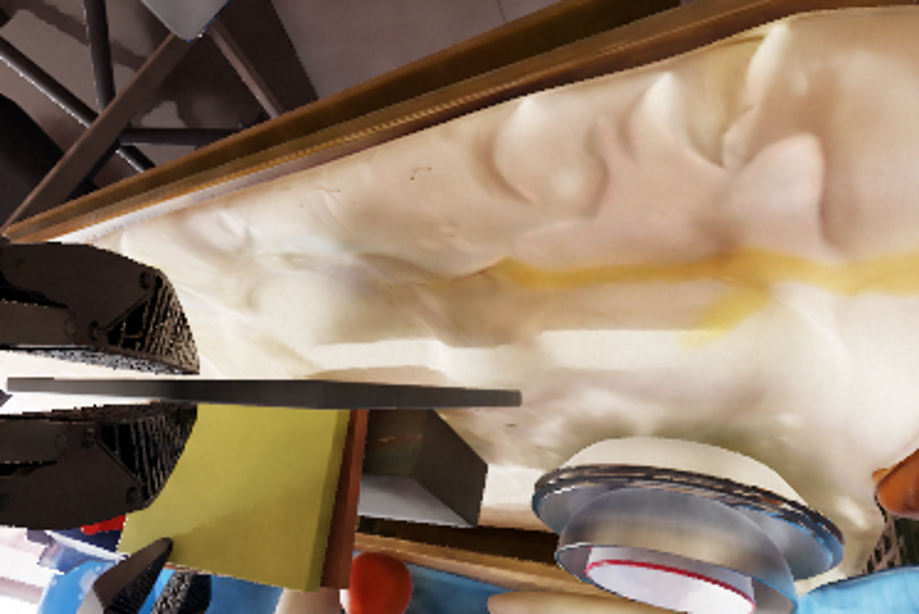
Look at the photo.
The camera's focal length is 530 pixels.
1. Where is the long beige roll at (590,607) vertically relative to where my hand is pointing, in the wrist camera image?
0.166 meters down
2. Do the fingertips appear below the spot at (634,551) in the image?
no
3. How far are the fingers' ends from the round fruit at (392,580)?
0.370 meters
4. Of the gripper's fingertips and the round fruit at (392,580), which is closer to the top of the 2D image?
the gripper's fingertips
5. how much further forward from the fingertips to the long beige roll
0.249 meters
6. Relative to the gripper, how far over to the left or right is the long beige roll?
0.203 meters to the right
